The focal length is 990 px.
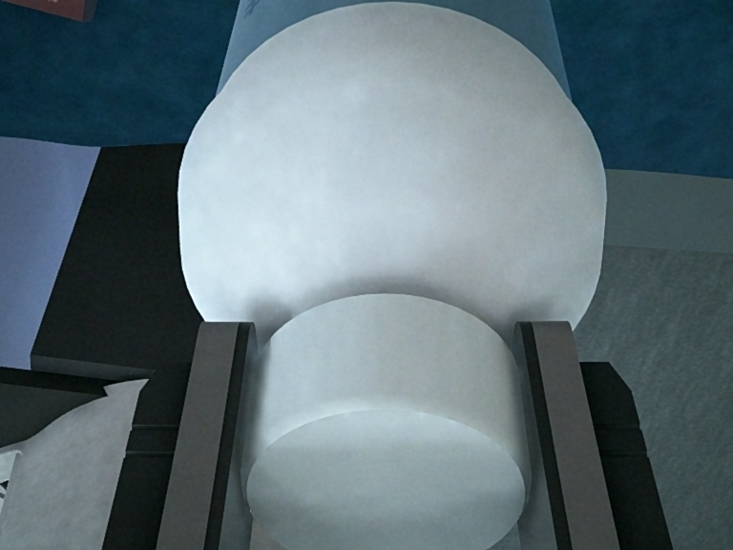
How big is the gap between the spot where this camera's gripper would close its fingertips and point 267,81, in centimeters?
4.7

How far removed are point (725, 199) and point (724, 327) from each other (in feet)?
0.819

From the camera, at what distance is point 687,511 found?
5.901ft

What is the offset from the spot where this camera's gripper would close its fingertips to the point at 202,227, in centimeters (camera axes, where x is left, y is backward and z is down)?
(2.6, -0.8, -2.3)

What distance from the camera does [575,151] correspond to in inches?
5.51

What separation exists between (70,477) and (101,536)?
0.121 ft

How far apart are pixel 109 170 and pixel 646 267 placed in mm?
1029

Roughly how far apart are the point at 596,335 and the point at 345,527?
1409 mm

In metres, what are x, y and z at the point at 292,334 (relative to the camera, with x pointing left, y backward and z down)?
(0.009, -0.123, 0.007)

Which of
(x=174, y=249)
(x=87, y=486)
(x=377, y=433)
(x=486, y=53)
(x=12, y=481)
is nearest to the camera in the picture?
(x=377, y=433)

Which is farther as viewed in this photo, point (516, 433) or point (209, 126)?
point (209, 126)

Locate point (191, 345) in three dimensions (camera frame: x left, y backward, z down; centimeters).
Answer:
(7.8, -43.9, 3.1)

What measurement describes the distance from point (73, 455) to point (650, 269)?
1.120m

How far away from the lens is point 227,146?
0.136m

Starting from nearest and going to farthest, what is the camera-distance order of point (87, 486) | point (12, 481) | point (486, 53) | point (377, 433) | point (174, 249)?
point (377, 433)
point (486, 53)
point (87, 486)
point (12, 481)
point (174, 249)

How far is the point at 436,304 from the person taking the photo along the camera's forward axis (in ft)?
0.399

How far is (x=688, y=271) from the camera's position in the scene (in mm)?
1402

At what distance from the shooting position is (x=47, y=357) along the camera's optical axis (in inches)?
16.49

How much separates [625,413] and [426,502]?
0.027 meters

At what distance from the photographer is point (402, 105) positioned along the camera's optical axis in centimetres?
12.9

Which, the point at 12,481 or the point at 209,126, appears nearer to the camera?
the point at 209,126

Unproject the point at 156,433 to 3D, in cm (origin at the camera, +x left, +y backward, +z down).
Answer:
(2.6, -12.0, 1.9)

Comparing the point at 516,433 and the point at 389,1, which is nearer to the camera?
the point at 516,433

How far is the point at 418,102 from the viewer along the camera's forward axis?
12.9 cm

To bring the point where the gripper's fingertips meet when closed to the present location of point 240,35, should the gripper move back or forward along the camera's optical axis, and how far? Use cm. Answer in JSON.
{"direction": "forward", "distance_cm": 3.2}

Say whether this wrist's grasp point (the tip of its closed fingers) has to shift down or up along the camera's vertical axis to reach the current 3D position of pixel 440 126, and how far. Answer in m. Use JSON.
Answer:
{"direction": "up", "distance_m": 0.036}

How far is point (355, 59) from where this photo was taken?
0.134 m
